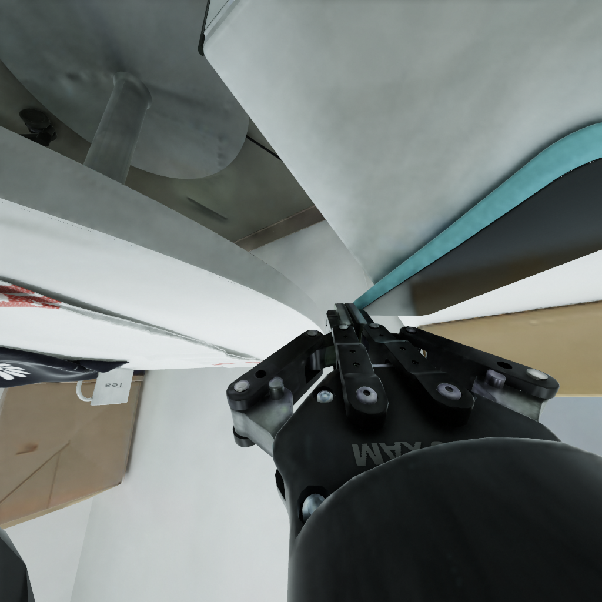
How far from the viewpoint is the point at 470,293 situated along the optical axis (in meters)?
0.138

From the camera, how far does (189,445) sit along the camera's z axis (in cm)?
109.0

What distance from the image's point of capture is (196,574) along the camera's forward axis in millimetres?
881

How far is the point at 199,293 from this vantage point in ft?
0.455

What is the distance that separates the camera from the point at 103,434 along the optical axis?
121.8 cm

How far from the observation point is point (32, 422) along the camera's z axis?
1.036 metres

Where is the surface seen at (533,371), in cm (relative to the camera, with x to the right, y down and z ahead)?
(8.9, 2.7, 8.4)

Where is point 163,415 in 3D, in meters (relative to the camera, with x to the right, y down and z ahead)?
(-0.786, 0.655, 1.258)

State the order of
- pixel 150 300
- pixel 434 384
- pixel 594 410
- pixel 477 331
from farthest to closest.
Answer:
pixel 594 410 → pixel 477 331 → pixel 150 300 → pixel 434 384

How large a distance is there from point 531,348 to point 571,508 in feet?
0.865

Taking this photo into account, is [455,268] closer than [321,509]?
No

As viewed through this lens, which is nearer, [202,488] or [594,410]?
[594,410]

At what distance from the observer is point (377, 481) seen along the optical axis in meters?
0.036

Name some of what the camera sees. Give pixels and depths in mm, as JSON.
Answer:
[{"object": "white towel", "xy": [152, 344], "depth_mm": 277}, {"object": "phone", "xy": [568, 227], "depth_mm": 77}, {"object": "white mug", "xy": [119, 381], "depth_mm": 631}]

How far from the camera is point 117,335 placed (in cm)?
22.2

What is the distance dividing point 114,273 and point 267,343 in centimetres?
24.4

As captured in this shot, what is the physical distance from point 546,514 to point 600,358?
0.915 feet

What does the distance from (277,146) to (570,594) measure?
83 millimetres
